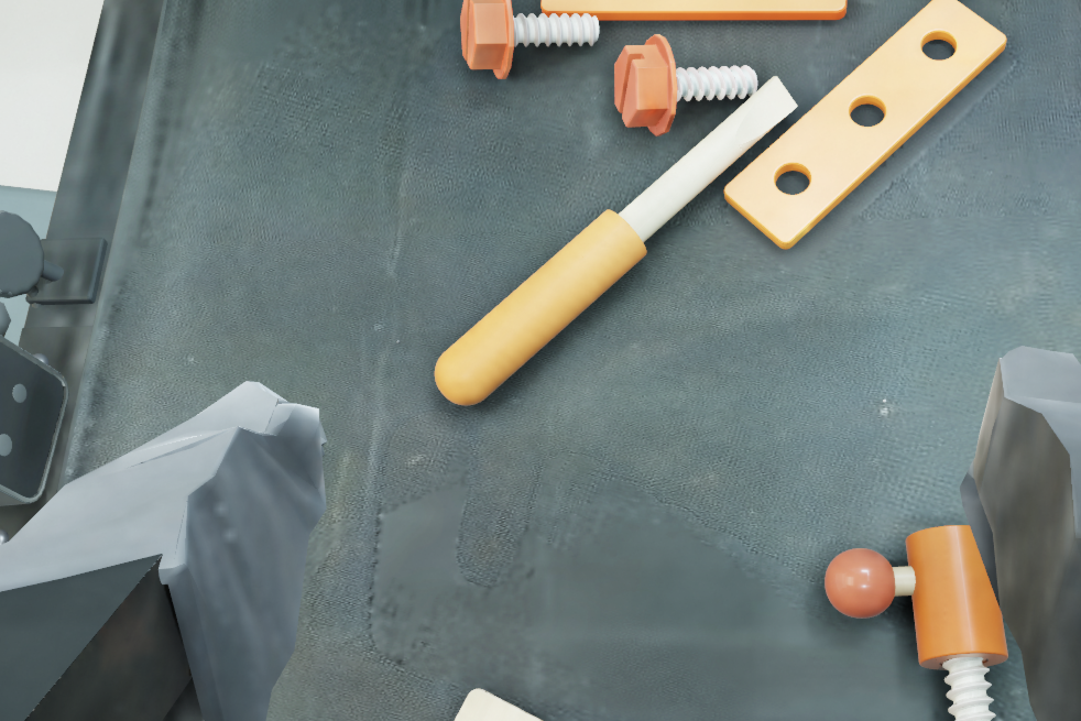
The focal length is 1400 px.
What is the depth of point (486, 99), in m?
0.498
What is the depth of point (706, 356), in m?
0.446
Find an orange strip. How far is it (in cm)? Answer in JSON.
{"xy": [829, 162], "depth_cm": 46.5}
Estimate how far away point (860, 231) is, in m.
0.459
